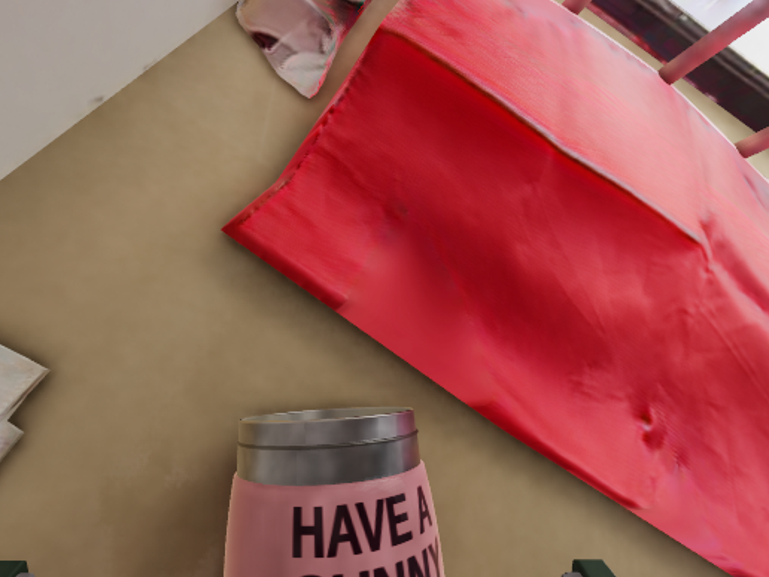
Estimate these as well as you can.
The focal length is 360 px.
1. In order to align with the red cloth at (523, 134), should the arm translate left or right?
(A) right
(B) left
A
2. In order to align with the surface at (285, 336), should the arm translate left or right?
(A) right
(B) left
B
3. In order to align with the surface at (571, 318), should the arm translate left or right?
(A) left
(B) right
B
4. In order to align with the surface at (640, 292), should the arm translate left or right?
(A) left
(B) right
B
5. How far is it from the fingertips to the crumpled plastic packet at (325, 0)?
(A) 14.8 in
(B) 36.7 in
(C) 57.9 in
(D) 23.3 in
A
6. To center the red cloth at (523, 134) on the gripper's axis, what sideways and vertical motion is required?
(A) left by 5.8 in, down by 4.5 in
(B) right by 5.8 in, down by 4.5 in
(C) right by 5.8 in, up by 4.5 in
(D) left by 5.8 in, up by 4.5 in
C
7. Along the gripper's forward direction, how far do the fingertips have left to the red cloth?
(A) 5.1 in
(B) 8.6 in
B
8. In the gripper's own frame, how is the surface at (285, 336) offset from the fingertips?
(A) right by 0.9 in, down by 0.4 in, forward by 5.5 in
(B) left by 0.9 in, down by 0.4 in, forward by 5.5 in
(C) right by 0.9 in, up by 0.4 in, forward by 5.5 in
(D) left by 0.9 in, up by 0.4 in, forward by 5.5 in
B
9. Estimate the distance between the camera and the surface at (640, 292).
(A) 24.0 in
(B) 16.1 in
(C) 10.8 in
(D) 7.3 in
C
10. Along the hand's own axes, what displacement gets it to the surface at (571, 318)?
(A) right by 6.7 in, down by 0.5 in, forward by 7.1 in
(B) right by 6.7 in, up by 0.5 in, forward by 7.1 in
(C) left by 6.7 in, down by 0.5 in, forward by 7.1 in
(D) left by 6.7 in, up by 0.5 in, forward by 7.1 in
A
